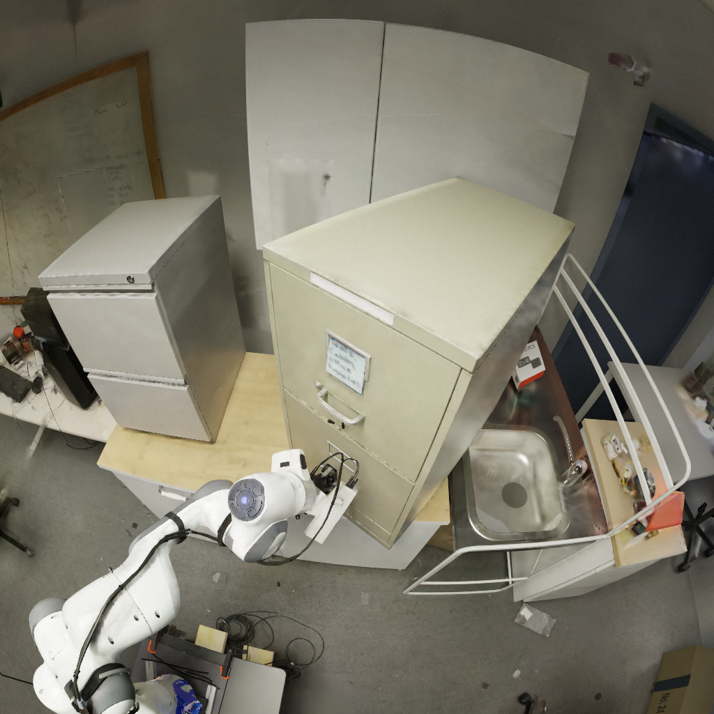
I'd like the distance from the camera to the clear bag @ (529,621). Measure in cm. approx. 140.5 centimeters
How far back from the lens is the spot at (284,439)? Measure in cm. approx. 118.0 centimeters
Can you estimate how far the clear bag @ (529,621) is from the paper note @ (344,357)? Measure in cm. approx. 191.0 centimeters
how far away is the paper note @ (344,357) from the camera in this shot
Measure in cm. approx. 55.1 centimeters
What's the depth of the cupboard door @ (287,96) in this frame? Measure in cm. approx. 80.9 centimeters
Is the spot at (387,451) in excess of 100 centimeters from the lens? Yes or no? no
